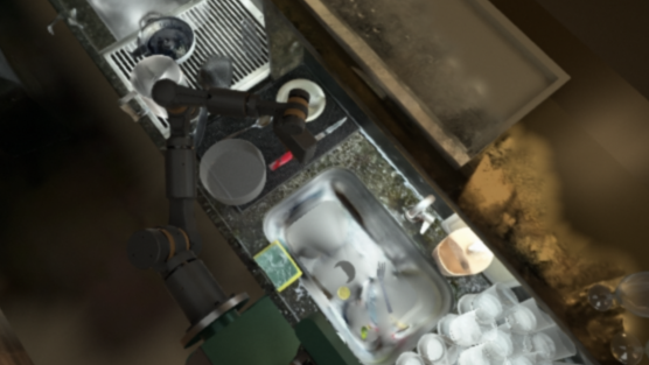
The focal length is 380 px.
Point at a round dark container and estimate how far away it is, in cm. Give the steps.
Pixel: (164, 30)
Edge pixels: (137, 35), (194, 42)
Size in pixels = √((194 − 137)² + (42 − 35)²) = 57 px
Physical size ≈ 18.3 cm
Depth = focal length × physical size ÷ size in pixels = 380 × 18.3 ÷ 57 = 122.0 cm
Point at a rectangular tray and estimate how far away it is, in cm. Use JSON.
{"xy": [430, 65], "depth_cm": 79.4}
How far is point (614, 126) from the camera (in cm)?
80.1
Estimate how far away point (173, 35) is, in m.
1.30
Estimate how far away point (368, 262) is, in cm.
131.5
